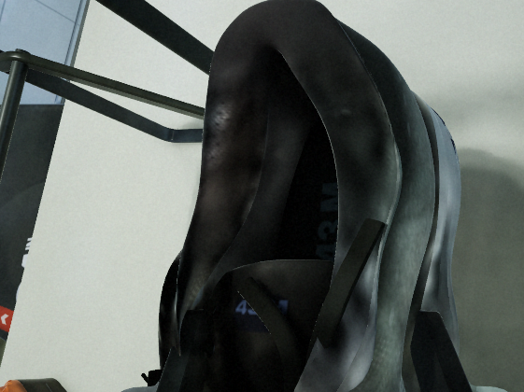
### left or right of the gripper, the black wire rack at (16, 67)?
Left.

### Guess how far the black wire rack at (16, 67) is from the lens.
~27.9 centimeters.

